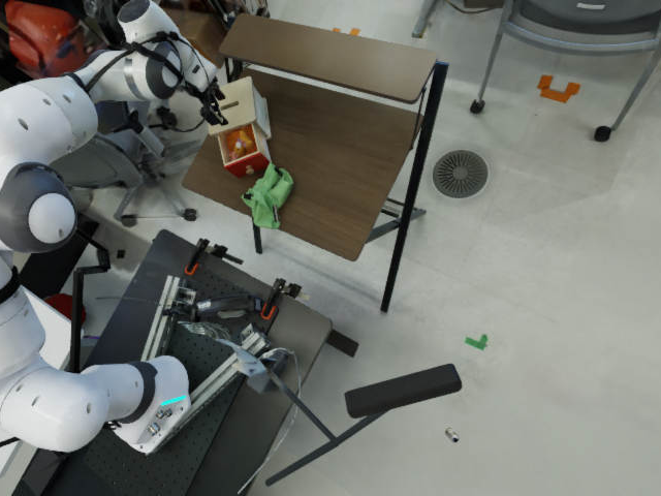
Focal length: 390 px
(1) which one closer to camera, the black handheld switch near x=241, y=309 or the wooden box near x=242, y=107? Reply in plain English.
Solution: Looks like the black handheld switch.
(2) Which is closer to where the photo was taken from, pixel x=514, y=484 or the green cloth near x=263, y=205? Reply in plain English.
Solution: The green cloth near x=263, y=205 is closest.
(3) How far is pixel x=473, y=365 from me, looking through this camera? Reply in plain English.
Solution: That's 152 centimeters.
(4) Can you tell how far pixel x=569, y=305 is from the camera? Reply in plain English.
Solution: 149 centimeters or so.
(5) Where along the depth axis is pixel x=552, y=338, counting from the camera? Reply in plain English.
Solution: Approximately 148 centimeters.
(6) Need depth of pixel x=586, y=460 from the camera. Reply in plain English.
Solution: I'd estimate 136 centimeters.
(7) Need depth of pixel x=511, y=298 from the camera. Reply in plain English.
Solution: Roughly 155 centimeters from the viewpoint.
